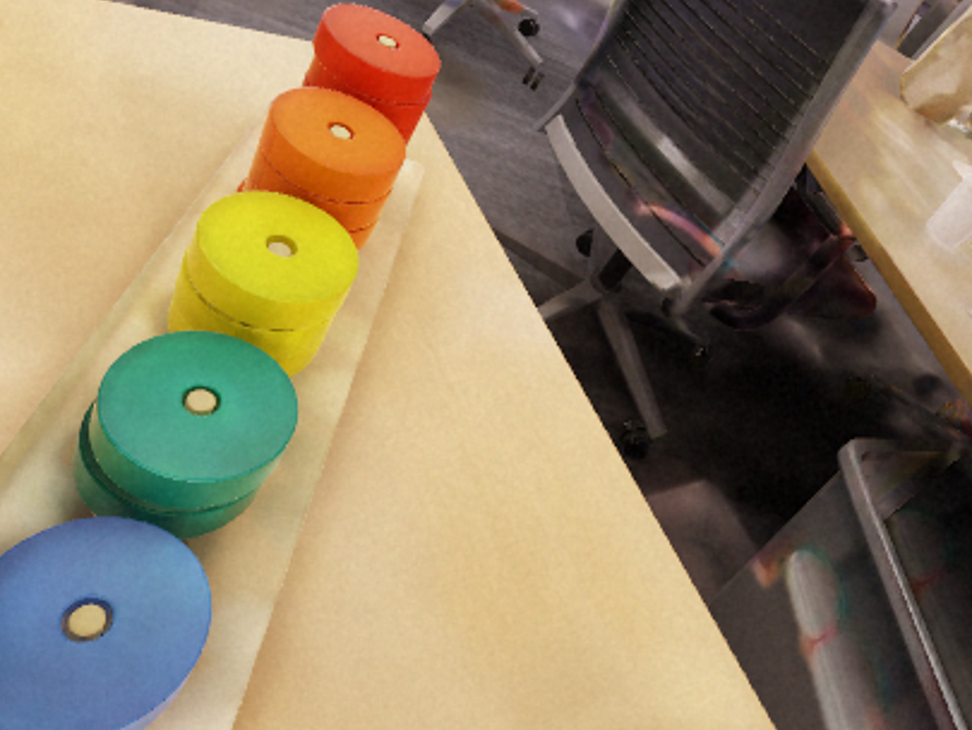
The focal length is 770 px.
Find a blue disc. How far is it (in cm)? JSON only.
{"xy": [78, 709], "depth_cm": 12.0}
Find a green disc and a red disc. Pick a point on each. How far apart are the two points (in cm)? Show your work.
Green disc: pixel (97, 488), depth ≈ 14.6 cm
Red disc: pixel (399, 70), depth ≈ 22.7 cm
Gap in the image plane ≈ 10.6 cm
Depth gap = 22.7 - 14.6 = 8.1 cm
Distance = sqrt(gap in the image plane^2 + depth gap^2) = sqrt(10.6^2 + 8.1^2) = 13.3 cm
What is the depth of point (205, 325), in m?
0.175
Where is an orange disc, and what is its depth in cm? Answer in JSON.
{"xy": [267, 181], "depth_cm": 20.3}
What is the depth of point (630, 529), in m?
0.232
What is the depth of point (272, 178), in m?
0.201
